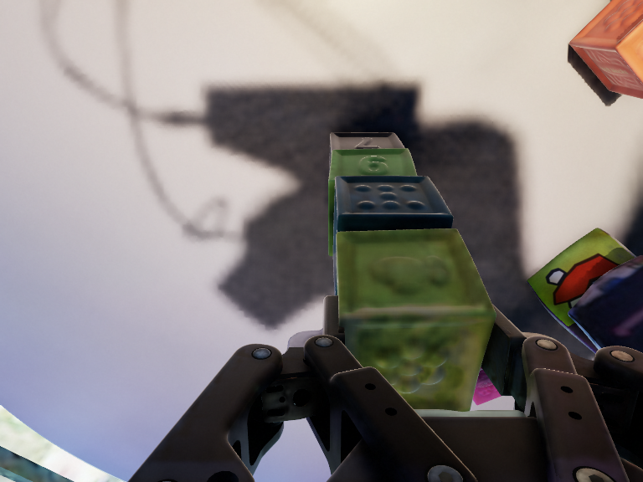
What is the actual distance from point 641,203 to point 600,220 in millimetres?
35

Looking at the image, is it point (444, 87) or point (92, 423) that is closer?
point (444, 87)

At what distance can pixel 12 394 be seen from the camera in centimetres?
48.3

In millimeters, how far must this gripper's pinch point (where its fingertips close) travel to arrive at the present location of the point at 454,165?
210

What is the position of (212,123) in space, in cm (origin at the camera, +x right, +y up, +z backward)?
(-8.9, 9.6, -31.9)

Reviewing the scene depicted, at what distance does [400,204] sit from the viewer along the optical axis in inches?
7.69

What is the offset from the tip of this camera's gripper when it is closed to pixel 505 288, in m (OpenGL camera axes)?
(0.154, -0.018, -0.235)

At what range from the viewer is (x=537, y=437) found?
8.5 cm

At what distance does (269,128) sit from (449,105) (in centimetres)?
14.6

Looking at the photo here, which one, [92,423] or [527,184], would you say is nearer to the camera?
[527,184]

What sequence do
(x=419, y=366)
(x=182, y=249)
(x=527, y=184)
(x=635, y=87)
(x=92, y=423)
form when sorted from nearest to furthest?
(x=419, y=366) < (x=635, y=87) < (x=527, y=184) < (x=182, y=249) < (x=92, y=423)

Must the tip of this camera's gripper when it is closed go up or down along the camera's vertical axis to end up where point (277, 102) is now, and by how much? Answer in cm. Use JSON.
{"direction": "up", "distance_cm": 14.1}

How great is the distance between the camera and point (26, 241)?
1.229 feet

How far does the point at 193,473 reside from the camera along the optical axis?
0.07m

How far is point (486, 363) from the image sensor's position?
5.67 inches

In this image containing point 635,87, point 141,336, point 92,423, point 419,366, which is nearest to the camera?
point 419,366

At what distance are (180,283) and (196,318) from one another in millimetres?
47

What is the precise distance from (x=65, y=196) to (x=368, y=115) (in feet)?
0.90

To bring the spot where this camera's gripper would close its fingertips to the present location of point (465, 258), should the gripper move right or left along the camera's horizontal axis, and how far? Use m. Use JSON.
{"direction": "right", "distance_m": 0.023}

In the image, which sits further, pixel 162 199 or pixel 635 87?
pixel 162 199

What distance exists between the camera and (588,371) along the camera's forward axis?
115 mm

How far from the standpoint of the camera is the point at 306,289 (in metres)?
0.40

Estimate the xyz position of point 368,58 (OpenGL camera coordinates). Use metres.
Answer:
(0.036, 0.137, -0.296)

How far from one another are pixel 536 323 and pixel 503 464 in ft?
1.33

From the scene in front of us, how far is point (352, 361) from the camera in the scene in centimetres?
10.8

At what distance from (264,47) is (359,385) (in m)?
0.27

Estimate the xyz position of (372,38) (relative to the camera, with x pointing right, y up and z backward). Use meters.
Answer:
(0.038, 0.149, -0.289)
